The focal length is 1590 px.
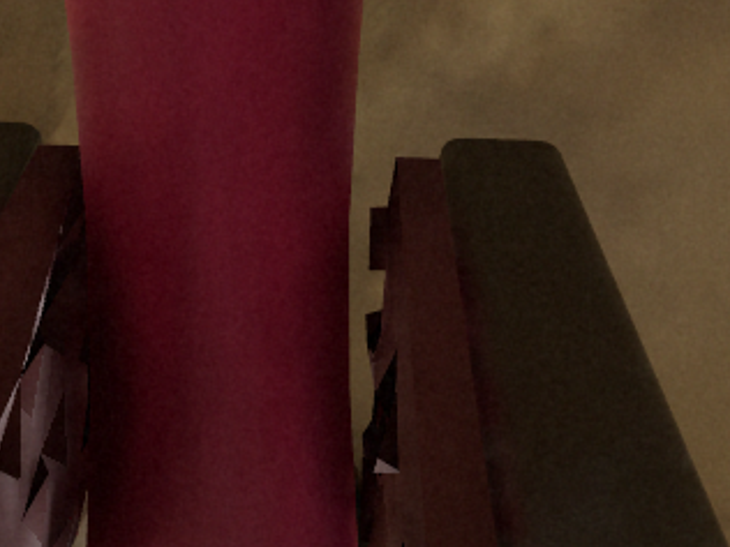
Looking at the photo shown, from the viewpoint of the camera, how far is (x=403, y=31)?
0.143 meters

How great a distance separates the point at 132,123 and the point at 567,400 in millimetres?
20

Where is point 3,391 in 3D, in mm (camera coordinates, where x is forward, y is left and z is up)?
(52, 12, -4)

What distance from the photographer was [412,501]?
4.7 cm

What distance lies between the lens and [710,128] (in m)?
0.136

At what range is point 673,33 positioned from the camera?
133 millimetres

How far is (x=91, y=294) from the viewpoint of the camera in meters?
0.065

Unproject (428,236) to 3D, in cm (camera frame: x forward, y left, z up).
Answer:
(6.2, -0.2, 0.1)

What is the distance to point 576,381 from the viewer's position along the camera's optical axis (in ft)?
0.168

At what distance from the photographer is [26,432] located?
0.058m

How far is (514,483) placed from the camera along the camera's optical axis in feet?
0.150

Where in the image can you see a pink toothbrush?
(206,499)
